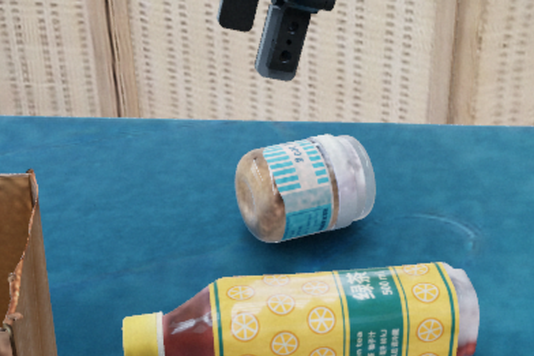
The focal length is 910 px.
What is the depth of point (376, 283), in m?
0.528
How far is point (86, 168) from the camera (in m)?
0.773
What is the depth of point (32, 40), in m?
1.415
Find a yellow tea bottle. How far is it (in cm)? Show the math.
Pixel: (244, 328)
Edges: (156, 339), (479, 315)
Apparent size = √((479 - 156)² + (339 - 315)²) = 324 px
Physical size ≈ 18.5 cm
Distance = focal length × physical size / apparent size = 910 × 18.5 / 324 = 52.0 cm
